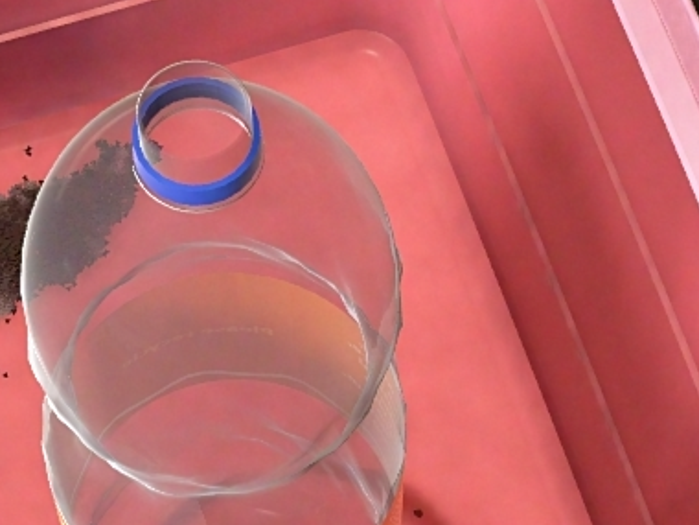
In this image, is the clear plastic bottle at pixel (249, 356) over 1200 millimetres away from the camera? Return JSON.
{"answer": false}
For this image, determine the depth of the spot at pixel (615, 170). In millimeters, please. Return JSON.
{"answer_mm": 877}
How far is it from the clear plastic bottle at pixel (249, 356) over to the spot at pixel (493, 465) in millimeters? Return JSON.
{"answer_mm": 346}
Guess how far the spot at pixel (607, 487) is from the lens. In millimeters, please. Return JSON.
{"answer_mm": 962}
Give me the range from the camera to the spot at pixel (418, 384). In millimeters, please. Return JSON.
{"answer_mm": 1012}
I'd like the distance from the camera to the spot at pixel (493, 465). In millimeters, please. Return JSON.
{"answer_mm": 1000}
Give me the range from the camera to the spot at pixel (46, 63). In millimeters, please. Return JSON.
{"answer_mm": 1024}
